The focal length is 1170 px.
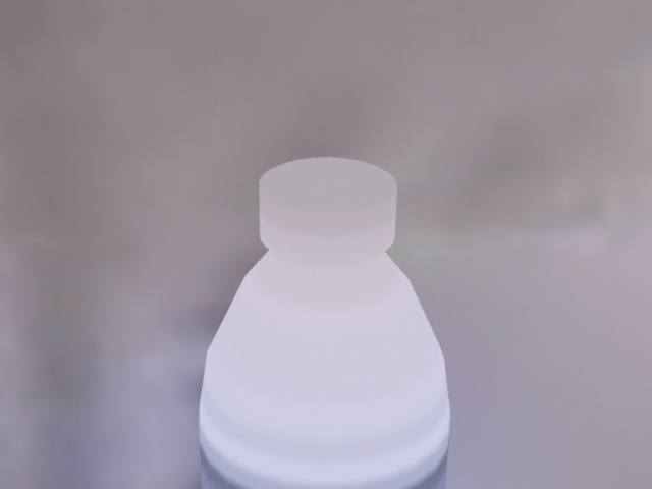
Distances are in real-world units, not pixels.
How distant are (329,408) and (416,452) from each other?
0.087 ft

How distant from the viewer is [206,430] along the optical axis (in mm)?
286

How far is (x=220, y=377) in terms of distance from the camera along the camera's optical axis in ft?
0.912

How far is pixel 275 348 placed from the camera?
0.878ft

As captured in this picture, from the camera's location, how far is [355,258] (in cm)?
26.4

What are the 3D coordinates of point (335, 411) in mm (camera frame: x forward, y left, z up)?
(265, -2, -38)

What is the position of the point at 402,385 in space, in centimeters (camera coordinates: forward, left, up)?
(27.1, -1.8, -3.3)

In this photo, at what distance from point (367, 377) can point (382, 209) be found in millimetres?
38

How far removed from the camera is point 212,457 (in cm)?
28.5

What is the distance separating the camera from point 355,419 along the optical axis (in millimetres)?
266

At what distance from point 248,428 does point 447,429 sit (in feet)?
0.169

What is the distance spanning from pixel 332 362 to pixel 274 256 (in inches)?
1.14

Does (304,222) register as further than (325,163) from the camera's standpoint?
No

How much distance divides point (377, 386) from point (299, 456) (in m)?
0.024

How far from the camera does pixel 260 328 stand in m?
0.270

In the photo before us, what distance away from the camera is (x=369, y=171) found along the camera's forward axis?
0.276 meters

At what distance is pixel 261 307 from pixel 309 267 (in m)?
0.015

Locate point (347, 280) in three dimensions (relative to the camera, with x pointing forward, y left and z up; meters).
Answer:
(0.268, -0.005, -0.008)

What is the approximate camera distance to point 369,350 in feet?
0.876
